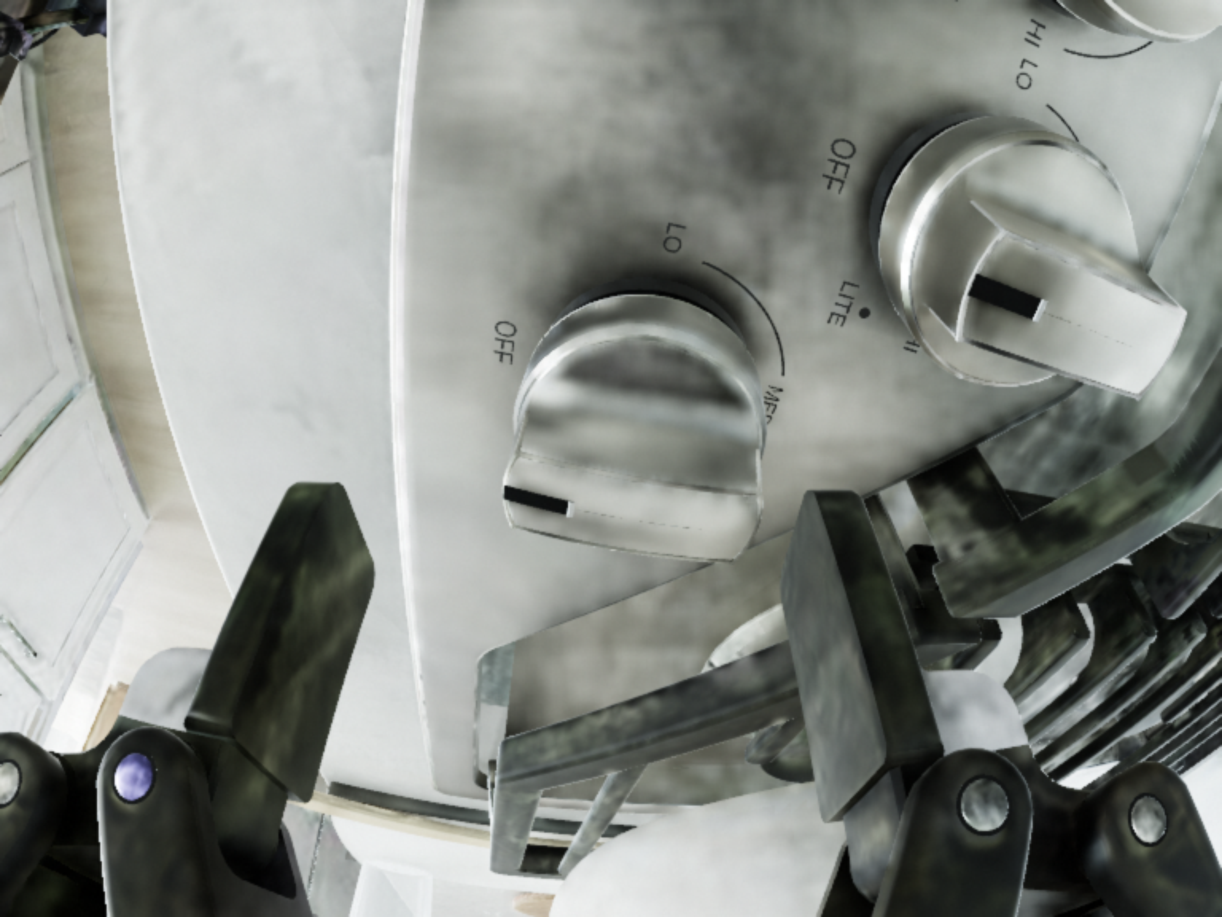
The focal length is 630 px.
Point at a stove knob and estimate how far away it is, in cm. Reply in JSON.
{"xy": [608, 438], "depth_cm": 9.1}
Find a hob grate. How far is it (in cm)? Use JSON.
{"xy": [712, 717], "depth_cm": 14.3}
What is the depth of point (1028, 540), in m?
0.114
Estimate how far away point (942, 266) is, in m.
0.070
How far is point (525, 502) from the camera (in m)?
0.091
